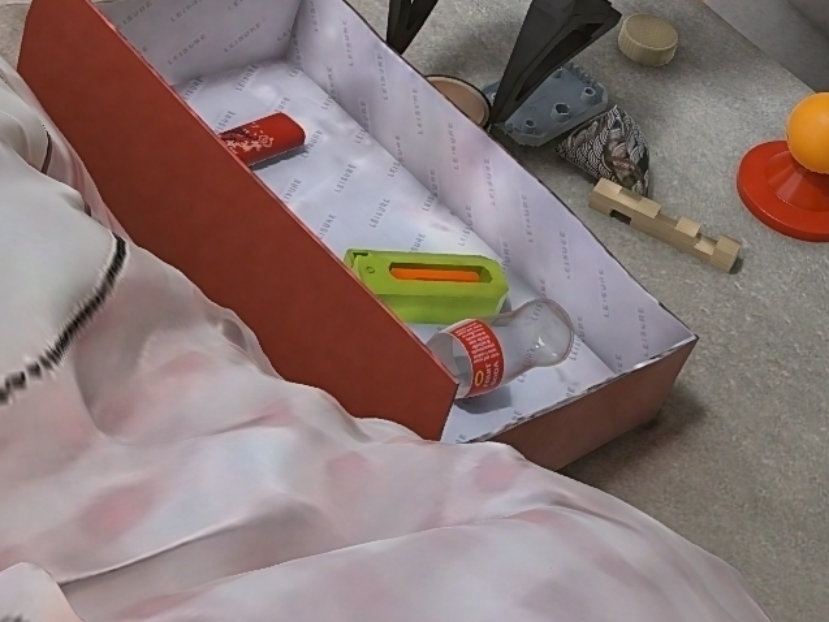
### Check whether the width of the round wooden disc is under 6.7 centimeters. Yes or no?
Yes.

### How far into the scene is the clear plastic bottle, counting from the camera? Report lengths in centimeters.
Along the camera's viewing axis, the clear plastic bottle is 80.4 centimeters out.

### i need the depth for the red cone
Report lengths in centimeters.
Looking through the camera, the red cone is about 97.6 centimeters away.

